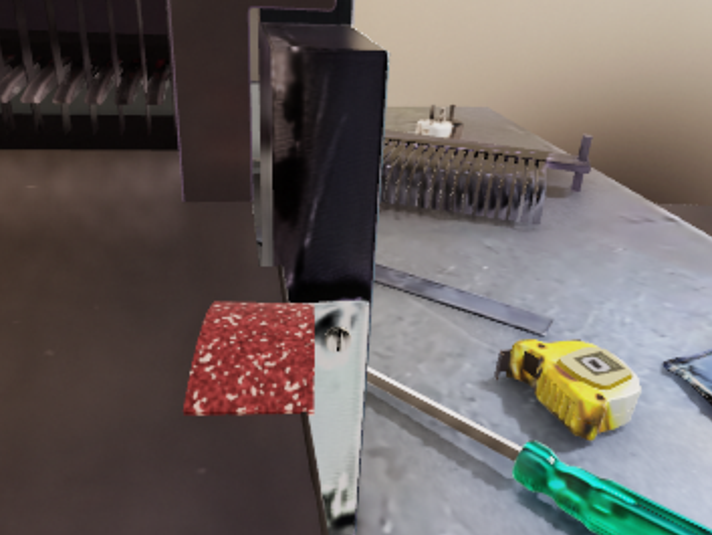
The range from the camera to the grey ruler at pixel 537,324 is 16.9 inches.
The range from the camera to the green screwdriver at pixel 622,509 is 10.4 inches.
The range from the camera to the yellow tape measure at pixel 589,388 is 13.0 inches.
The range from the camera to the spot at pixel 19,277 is 6.8 inches.
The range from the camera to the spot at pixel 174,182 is 9.8 inches.
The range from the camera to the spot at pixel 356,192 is 7.3 inches.
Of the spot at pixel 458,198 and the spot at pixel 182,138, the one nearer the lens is the spot at pixel 182,138.
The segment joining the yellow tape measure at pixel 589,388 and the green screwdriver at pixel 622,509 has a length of 3.0 inches.
